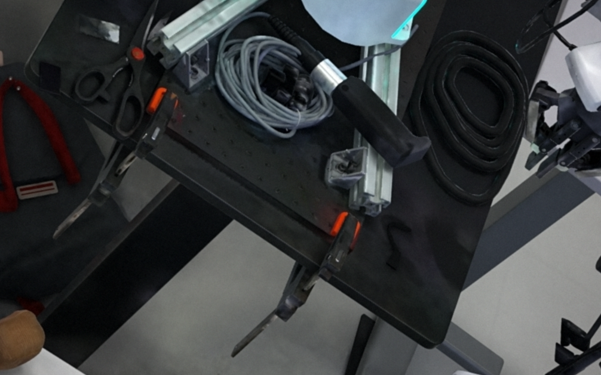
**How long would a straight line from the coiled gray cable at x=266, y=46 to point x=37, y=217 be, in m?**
That's roughly 0.68 metres.

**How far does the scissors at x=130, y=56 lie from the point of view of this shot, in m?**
That's 2.57 metres.

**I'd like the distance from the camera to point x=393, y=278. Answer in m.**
About 2.63 metres.

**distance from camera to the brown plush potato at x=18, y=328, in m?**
That's 2.54 metres.

